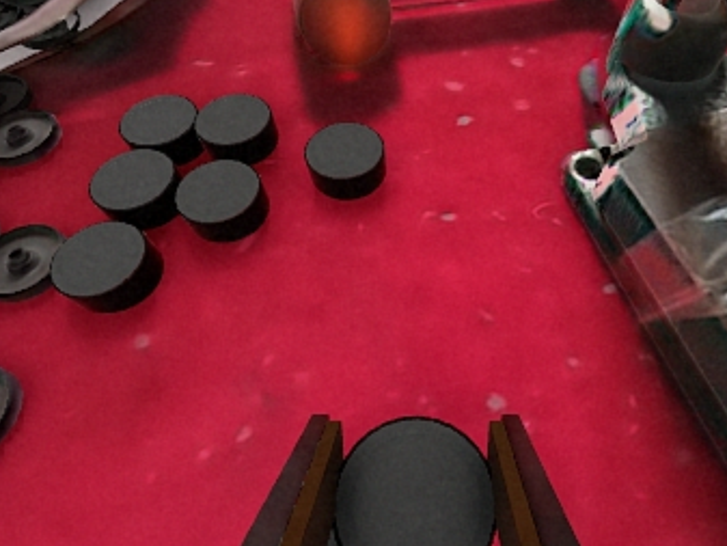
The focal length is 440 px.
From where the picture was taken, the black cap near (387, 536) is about 8.4 cm away.
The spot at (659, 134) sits 15.6 cm from the camera.
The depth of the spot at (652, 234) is 13.8 cm.
